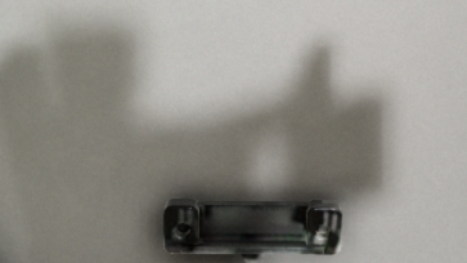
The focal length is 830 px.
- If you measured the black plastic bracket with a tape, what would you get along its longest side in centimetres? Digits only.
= 6.0
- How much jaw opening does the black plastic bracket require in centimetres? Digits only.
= 2.1
